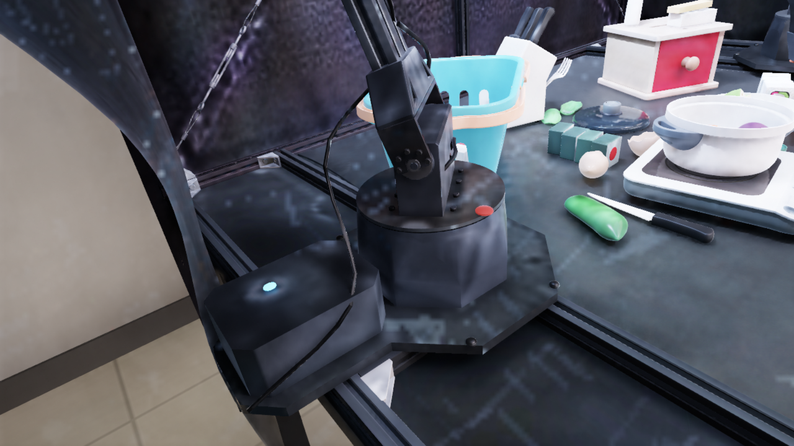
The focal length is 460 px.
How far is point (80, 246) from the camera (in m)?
1.314
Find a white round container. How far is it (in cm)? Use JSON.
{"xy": [682, 128], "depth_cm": 48.3}
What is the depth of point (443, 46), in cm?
90.7
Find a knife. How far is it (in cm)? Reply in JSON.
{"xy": [703, 236], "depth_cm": 44.1}
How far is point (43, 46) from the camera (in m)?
0.245
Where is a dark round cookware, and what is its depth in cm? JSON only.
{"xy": [615, 121], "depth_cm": 70.9}
